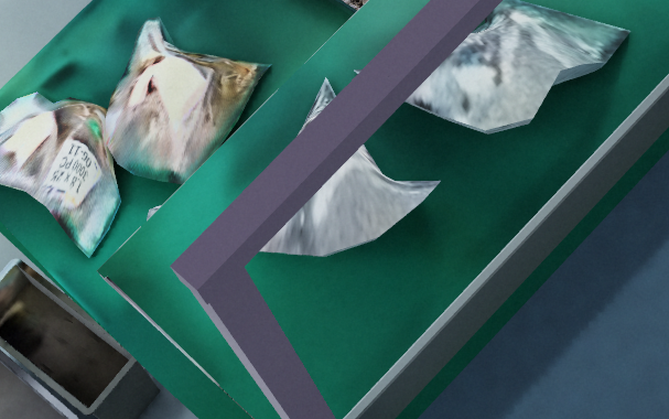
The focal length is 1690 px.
Could you estimate how far point (563,27) is from the camera? Measure in metres. No need to be exact. Number only.
1.9
For this photo, is the narrow crate at pixel (78,371) or point (576,217) closer to the camera?
point (576,217)
Point (573,111) is how far from the camera? Measure in metres. No need to be exact. Number only.
1.9
Tell me the distance from the viewpoint to point (85,1). Measure in metres. No need to be exact. Number only.
3.4
i need the depth for point (605,93)
Measure in metres. No need to be exact. Number only.
1.9
Measure the narrow crate at pixel (78,371) to point (605,93), straight line. Measure in metres. No need to be exact. Number only.
1.3
quick q: point (578,337) under 0.77 m from the cam?
No.
